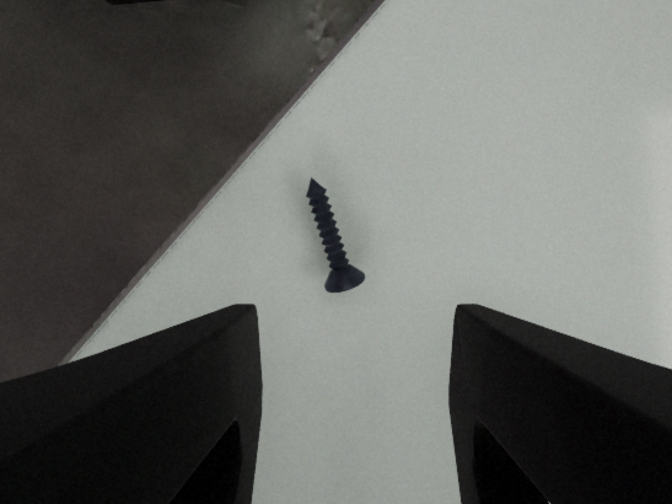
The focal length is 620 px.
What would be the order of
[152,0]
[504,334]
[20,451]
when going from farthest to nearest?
1. [152,0]
2. [504,334]
3. [20,451]

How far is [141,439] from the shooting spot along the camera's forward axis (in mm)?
37

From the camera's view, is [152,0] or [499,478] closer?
[499,478]

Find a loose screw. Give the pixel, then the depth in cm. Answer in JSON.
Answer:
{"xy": [349, 279], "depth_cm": 10.1}

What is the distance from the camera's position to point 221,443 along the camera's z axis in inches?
2.48

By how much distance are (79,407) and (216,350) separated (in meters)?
0.022

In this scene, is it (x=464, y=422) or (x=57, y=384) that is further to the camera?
(x=464, y=422)

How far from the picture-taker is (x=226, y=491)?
0.060 meters

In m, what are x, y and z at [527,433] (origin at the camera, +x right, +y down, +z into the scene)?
(0.014, 0.013, 0.045)

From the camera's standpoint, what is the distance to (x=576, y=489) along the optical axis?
3.7 cm

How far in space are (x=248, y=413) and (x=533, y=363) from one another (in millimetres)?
35

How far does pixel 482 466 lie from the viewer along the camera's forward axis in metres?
0.062

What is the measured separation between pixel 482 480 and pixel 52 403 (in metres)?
0.043

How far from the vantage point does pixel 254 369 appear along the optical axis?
2.83 inches

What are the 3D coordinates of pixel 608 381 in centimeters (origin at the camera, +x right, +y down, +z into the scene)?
(1.6, 0.8, 3.5)

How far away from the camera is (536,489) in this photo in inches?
2.35

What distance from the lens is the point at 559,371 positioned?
39 millimetres
